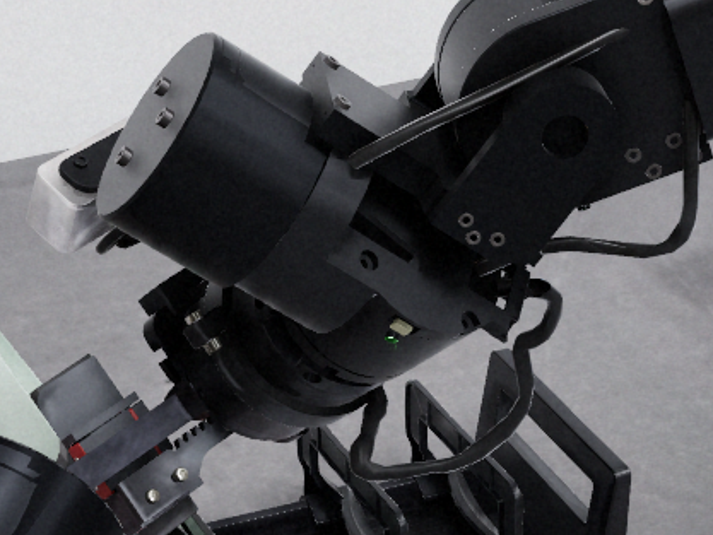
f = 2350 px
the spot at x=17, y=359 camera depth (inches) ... 41.1
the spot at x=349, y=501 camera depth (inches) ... 42.6
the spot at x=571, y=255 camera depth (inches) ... 53.8
